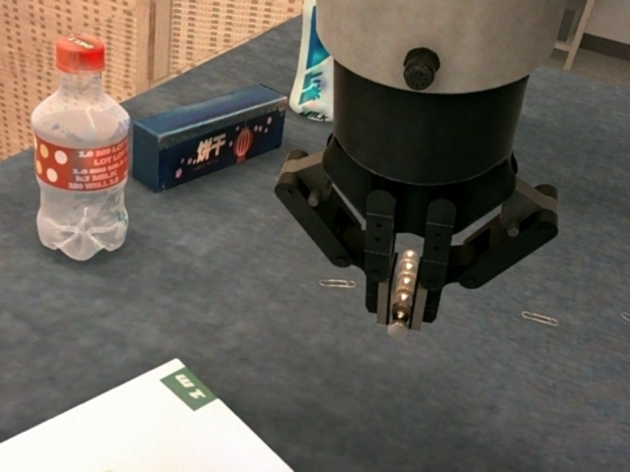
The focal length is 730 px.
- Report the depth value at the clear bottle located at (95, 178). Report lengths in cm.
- 48.0 centimetres
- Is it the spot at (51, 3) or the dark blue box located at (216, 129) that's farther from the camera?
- the spot at (51, 3)
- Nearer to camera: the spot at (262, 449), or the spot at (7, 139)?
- the spot at (262, 449)
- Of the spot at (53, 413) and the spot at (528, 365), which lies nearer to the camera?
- the spot at (53, 413)
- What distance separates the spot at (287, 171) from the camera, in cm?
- 33.4 centimetres
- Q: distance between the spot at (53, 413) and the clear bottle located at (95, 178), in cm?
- 15.7 centimetres
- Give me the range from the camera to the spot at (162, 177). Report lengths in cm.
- 60.9 centimetres
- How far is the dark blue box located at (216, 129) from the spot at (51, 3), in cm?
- 84.6 centimetres
